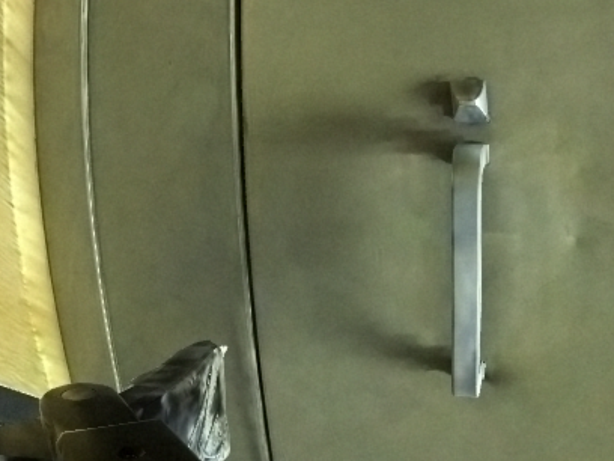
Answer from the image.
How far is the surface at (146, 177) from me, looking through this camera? I'd estimate 25.3 cm.
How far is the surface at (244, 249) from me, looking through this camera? I'd estimate 24.2 cm.
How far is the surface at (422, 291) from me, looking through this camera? I'd estimate 21.7 cm.
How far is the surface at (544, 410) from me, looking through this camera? I'd estimate 21.0 cm.
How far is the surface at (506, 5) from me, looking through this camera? I'd estimate 18.4 cm.
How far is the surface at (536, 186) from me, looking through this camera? I'd estimate 19.4 cm.
